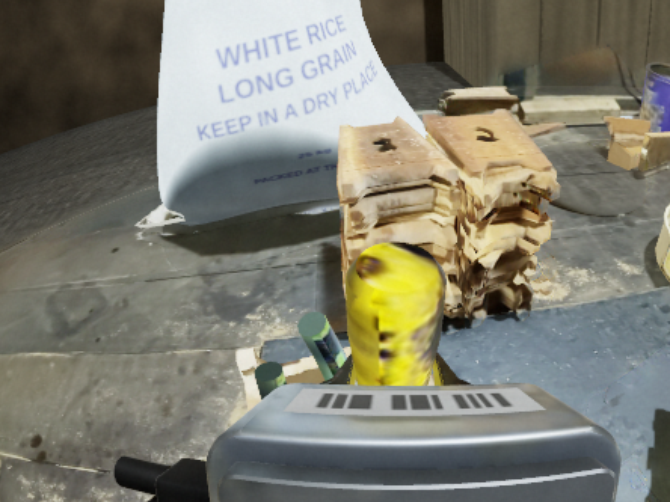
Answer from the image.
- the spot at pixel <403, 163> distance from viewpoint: 39.0cm
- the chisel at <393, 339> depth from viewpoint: 14.5cm
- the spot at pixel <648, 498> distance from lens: 25.4cm
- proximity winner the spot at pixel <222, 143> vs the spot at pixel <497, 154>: the spot at pixel <497, 154>
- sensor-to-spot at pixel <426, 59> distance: 168.1cm
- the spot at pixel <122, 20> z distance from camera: 156.0cm
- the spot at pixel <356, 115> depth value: 53.5cm
